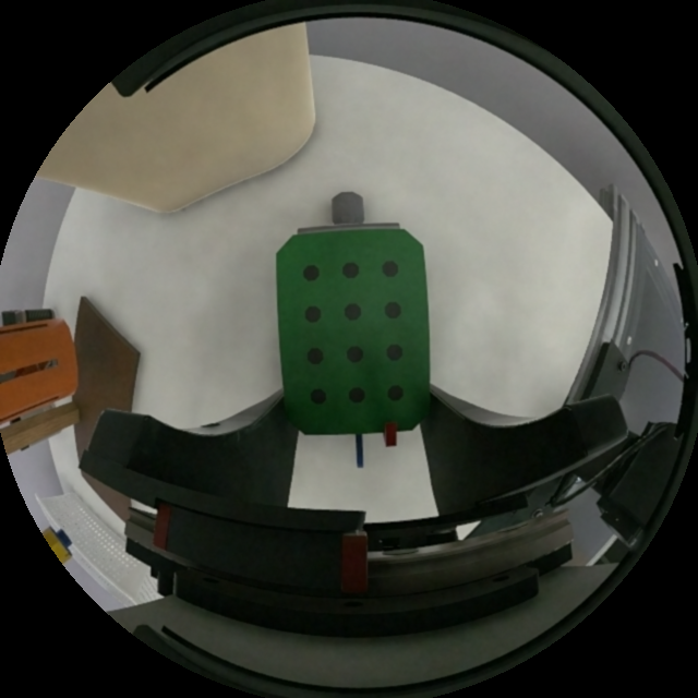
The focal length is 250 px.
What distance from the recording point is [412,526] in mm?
61

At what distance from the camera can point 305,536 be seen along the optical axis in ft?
0.078

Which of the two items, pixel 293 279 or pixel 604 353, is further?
pixel 604 353

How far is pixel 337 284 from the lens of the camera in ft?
0.336

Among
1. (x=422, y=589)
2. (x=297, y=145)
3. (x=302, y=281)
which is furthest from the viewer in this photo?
(x=297, y=145)

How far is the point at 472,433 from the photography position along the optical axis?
2.75 inches

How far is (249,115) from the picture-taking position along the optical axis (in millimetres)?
83

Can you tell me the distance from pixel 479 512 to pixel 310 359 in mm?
89

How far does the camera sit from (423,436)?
0.412ft

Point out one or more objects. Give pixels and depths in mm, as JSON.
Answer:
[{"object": "green box", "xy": [366, 360], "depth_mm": 105}]

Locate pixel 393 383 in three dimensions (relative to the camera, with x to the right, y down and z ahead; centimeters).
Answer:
(1.9, 1.5, 10.6)

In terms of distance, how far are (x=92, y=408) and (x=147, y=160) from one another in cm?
28.7

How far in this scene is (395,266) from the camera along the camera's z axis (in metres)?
0.101

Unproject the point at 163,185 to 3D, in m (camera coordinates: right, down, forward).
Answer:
(-0.130, -0.114, 0.111)

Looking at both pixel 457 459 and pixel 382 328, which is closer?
pixel 457 459

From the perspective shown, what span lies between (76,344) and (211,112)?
0.997ft

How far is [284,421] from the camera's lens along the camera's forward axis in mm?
113

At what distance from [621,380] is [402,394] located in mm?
267
